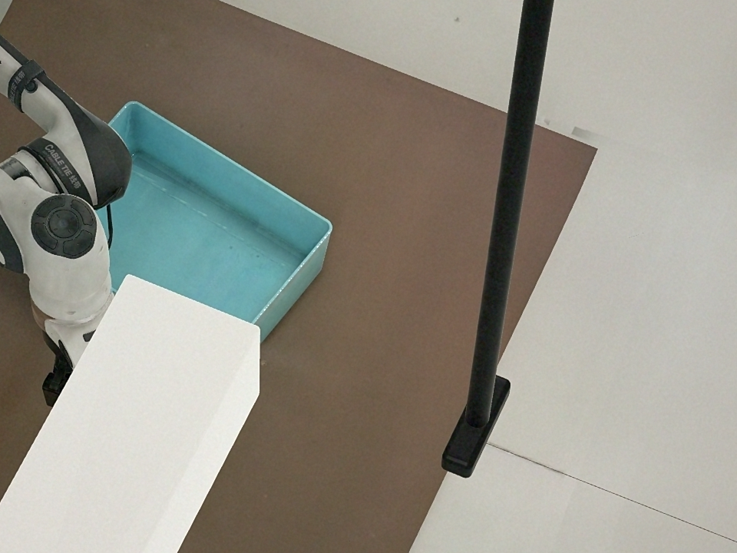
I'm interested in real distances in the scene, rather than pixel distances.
Straight-line distance, the spot at pixel x=238, y=528 to the spot at pixel x=414, y=489: 0.22 metres.
From the camera, the spot at pixel x=336, y=217 is more distant than the spot at pixel x=64, y=122 by 0.66 metres.
Looking through the camera, the spot at pixel x=414, y=489 is about 3.75 metres away.
The camera is separated from the spot at pixel x=238, y=528 by 3.72 metres.
The distance from the camera to the spot at pixel x=368, y=538 comes out to 3.71 metres.
